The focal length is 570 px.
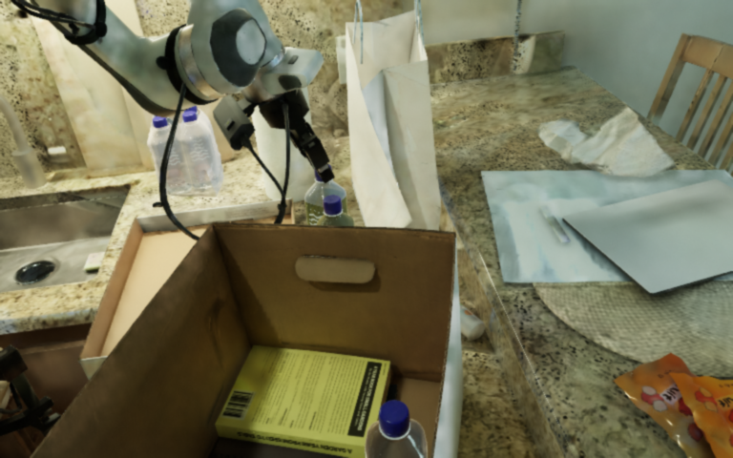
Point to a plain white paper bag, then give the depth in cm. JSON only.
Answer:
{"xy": [407, 164], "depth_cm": 93.2}

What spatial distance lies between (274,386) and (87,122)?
961 mm

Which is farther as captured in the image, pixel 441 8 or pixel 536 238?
pixel 441 8

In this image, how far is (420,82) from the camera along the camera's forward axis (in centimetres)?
84.3

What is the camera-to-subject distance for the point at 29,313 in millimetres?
998

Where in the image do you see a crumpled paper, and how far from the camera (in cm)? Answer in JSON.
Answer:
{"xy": [601, 151], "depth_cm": 104.2}

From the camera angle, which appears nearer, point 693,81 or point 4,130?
point 4,130

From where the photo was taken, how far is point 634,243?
0.827 metres

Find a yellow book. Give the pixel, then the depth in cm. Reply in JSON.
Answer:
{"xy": [270, 377], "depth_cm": 78.5}

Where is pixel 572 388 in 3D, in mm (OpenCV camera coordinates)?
(231, 180, 642)

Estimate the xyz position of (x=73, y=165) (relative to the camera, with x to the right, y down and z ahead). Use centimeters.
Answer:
(-75.4, -16.3, 146.5)

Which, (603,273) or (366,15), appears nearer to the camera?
(603,273)

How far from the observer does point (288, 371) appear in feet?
2.593

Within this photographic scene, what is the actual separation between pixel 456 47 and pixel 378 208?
62.2 centimetres

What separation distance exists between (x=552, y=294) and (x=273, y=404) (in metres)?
0.399

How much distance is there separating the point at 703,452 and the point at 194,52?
699 mm

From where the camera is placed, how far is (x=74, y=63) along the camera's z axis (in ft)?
4.324

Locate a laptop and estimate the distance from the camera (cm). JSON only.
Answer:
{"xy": [700, 214], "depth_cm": 87.9}

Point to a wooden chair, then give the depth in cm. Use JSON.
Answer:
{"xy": [719, 63], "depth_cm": 130.5}

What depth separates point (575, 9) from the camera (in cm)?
145.4

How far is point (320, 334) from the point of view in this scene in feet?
2.610

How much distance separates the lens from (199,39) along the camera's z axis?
68.1cm
